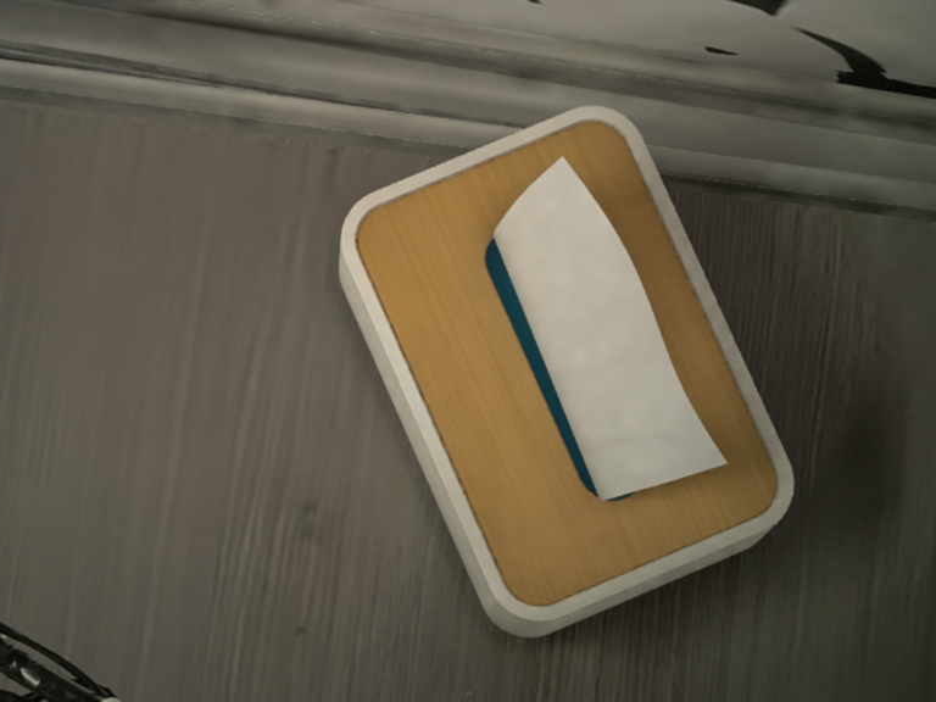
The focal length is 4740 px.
How much length does the tissue box near (382, 346) have? A rough figure will do.
0.2 m

Does the tissue box near (382, 346) surpass 0.2 m in width?
A) No
B) Yes
A

